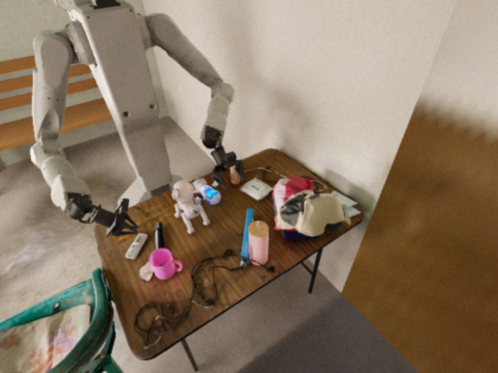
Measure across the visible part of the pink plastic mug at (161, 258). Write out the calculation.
Actual span ≈ 11.5 cm
Edge pixels: (156, 249), (172, 275)
Span in the image = sqrt((172 - 156)^2 + (275 - 249)^2) = 31 px
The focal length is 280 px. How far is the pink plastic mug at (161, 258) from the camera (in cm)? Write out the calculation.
Distance from the camera = focal length * actual span / span in the image = 280 * 11.5 / 31 = 103.9 cm
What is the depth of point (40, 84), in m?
1.083
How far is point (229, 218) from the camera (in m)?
1.316
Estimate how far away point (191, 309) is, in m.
1.003
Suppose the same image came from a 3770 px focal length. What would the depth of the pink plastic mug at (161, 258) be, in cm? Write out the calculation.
Distance from the camera = focal length * actual span / span in the image = 3770 * 11.5 / 31 = 1398.5 cm
